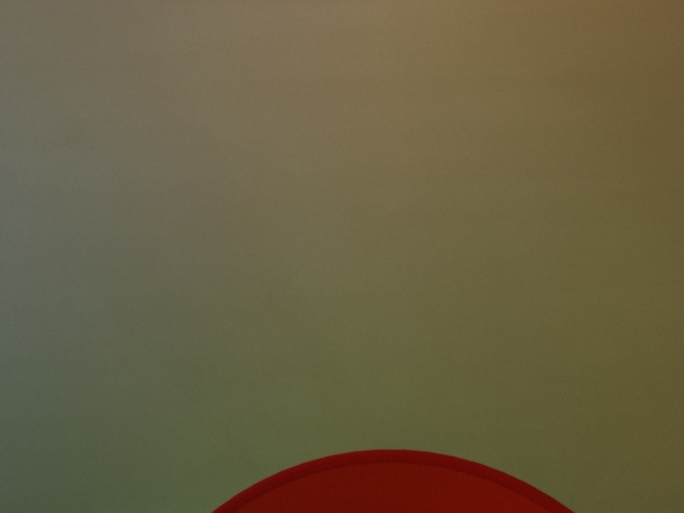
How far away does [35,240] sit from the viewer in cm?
20.7

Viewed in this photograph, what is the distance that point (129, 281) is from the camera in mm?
203

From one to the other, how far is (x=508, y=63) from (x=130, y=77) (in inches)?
4.04

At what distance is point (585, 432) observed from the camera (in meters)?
0.191

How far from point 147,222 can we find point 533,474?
112 millimetres

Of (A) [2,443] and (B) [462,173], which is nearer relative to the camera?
(A) [2,443]

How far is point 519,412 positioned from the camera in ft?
0.632

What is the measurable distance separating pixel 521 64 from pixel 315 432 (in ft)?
0.367

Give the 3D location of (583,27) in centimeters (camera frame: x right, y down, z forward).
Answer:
(6.6, -6.2, 22.6)

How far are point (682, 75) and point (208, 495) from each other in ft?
0.533

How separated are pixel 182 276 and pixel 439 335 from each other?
65 mm

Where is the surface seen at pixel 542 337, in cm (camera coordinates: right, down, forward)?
(4.8, 1.9, 19.8)

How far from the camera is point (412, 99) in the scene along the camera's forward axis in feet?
0.719

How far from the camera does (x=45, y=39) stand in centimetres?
22.6

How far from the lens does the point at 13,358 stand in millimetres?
197

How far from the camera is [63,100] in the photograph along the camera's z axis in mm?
220

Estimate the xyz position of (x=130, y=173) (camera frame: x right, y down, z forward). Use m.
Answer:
(-0.056, -0.022, 0.213)

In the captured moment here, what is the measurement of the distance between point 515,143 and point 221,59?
8.2cm

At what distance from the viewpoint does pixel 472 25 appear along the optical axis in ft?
0.743

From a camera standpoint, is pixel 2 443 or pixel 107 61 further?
pixel 107 61
